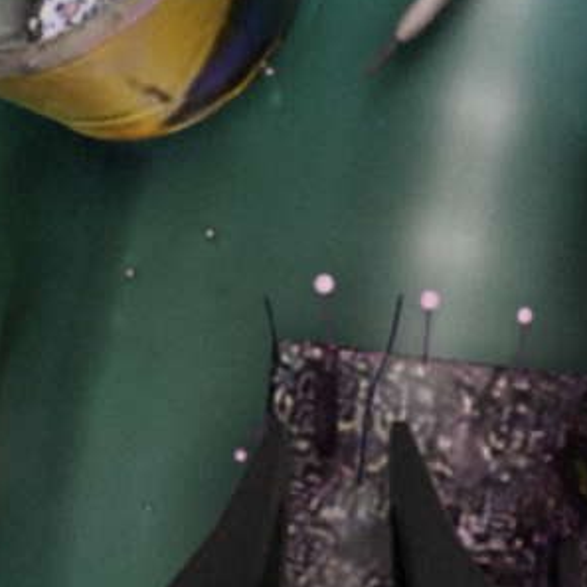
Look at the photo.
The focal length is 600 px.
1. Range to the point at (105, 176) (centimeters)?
16.0 cm.
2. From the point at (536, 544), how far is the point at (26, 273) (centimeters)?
16.1 cm.
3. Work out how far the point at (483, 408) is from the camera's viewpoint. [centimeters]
13.9 cm.
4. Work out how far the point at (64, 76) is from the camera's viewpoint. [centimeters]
10.5 cm.
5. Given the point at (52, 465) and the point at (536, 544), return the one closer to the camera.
The point at (536, 544).
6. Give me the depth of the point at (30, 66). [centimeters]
10.0 cm.
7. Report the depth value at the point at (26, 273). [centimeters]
16.5 cm.
